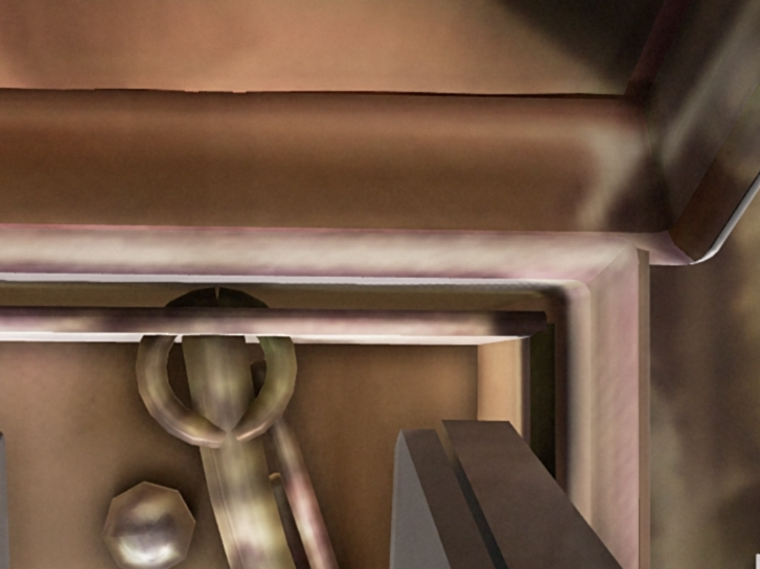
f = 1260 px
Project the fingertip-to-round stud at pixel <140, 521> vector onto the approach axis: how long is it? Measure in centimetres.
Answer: 2.7
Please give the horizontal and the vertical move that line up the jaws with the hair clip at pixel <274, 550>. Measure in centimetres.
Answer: right: 0.5, then down: 1.0
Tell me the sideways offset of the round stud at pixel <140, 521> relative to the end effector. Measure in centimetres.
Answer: left: 0.6
